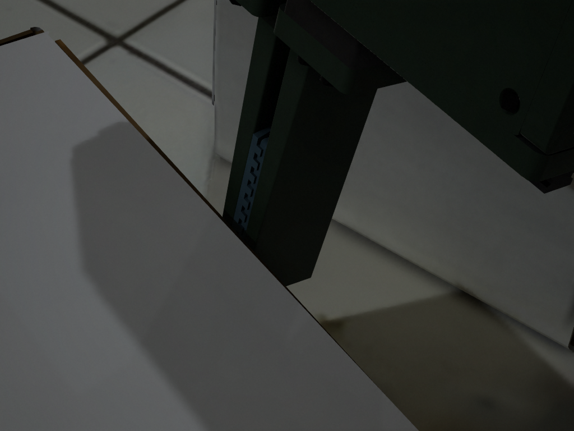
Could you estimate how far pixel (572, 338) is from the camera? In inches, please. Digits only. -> 18.3
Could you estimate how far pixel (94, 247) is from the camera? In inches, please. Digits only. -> 10.7
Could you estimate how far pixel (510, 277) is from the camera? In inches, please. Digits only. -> 18.1
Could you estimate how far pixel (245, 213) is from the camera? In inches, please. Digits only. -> 11.2
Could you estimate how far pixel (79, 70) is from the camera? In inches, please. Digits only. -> 12.5
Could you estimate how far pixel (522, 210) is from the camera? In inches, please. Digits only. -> 17.1
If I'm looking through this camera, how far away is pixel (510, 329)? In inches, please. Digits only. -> 18.6
